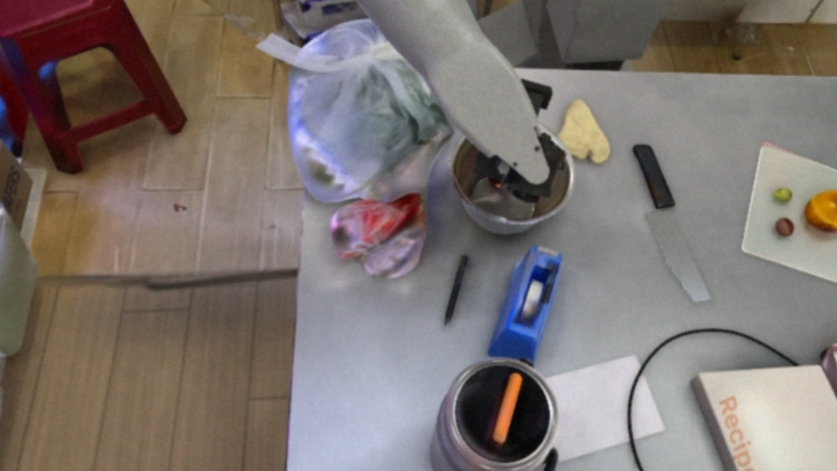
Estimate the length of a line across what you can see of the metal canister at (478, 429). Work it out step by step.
Actual span ≈ 14.0 cm
Edges: (434, 429), (558, 429)
Span in pixels = 558 - 434 = 124 px
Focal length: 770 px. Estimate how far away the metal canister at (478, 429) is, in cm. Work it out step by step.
Distance = focal length * actual span / span in pixels = 770 * 14.0 / 124 = 86.9 cm
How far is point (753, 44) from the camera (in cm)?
254.0
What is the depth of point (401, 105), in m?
1.088
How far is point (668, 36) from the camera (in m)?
2.513
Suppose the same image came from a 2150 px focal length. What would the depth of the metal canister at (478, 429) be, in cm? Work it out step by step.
Distance = focal length * actual span / span in pixels = 2150 * 14.0 / 124 = 242.7 cm
